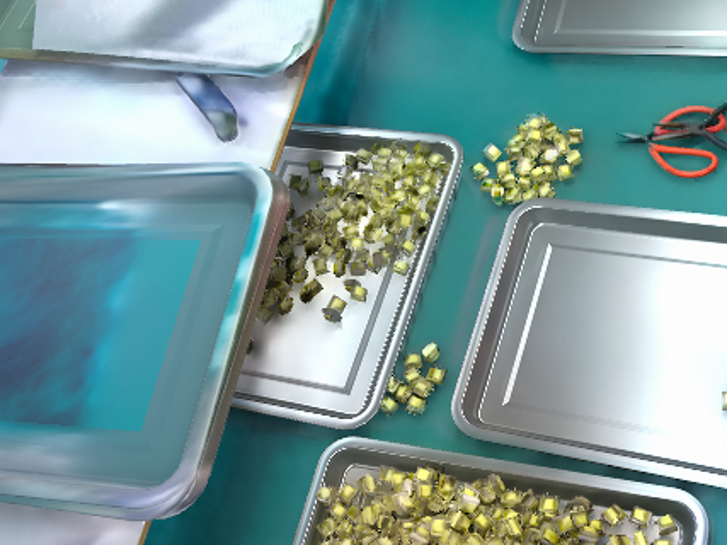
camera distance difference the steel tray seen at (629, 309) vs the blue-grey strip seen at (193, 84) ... 17.6 cm
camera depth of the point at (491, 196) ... 127.6 cm
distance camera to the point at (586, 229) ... 121.5 cm
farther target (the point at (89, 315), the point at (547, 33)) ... the point at (547, 33)
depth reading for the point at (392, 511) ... 110.5 cm
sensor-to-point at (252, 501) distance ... 115.8 cm
